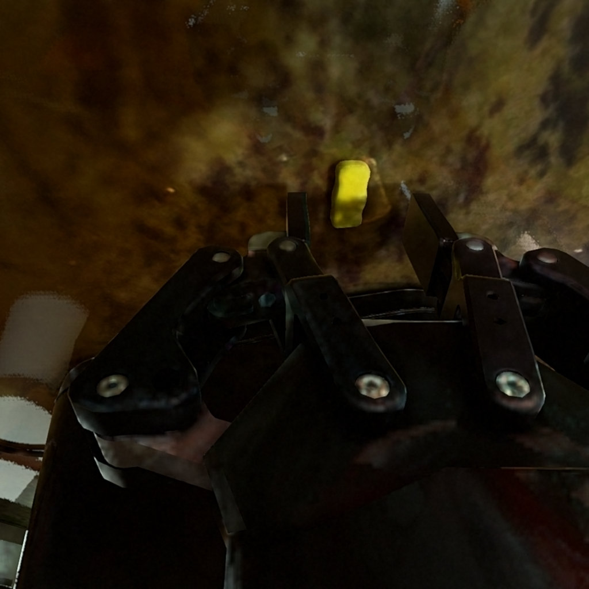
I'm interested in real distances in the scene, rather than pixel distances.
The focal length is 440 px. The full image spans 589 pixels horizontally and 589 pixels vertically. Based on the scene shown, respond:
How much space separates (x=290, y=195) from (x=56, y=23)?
0.282 feet

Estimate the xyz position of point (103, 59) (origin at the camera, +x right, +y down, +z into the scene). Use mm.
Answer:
(-59, -73, 136)

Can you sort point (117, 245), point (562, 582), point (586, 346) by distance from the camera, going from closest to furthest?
point (562, 582) < point (586, 346) < point (117, 245)

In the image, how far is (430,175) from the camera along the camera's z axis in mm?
174

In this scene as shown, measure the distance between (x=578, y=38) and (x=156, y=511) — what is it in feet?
0.742

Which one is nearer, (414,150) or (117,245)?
(414,150)

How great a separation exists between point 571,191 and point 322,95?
0.377ft

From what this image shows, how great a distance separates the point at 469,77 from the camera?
14.7 cm

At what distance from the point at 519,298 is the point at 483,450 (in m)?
0.067

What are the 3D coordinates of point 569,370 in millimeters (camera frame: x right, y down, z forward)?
(75, 21, 119)

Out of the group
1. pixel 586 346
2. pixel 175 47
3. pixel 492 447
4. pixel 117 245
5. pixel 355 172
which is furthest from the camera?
pixel 117 245

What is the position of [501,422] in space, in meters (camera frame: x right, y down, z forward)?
(0.036, 0.023, 0.077)

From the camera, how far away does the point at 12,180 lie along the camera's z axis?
16.4 centimetres

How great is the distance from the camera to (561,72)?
0.484 ft

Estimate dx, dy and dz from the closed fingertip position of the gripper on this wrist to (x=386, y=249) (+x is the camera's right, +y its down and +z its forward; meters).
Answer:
(0.019, 0.010, 0.032)

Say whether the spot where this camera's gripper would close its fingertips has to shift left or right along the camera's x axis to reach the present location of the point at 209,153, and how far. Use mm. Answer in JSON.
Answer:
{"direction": "left", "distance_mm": 54}

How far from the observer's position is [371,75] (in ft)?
0.473

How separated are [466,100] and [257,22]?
75 mm

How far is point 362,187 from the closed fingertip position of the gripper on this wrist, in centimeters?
1.1

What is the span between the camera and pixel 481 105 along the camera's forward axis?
0.506 feet

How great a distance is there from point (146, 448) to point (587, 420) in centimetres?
8.2

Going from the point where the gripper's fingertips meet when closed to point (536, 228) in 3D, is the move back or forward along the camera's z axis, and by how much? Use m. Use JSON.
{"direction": "forward", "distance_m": 0.029}

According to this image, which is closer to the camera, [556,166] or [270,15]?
[270,15]

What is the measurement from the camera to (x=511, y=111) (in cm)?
15.7

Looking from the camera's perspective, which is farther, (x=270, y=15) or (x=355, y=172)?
(x=355, y=172)

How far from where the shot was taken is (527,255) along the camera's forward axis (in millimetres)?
123

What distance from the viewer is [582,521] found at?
0.131 feet
